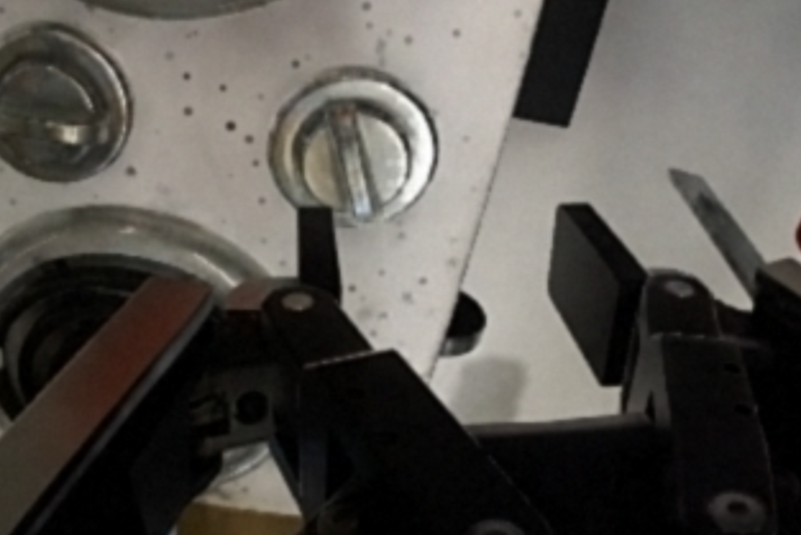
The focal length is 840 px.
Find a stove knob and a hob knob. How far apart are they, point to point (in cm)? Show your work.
Stove knob: at (351, 152), depth ~ 24.0 cm
Hob knob: at (39, 106), depth ~ 24.1 cm
Difference across the image ~ 9.4 cm
Depth difference = 24.1 - 24.0 = 0.1 cm
Total distance = sqrt(difference across the image**2 + depth difference**2) = sqrt(9.4**2 + 0.1**2) = 9.4 cm
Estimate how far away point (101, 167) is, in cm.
25.9
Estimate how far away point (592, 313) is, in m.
0.146
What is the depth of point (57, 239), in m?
0.266
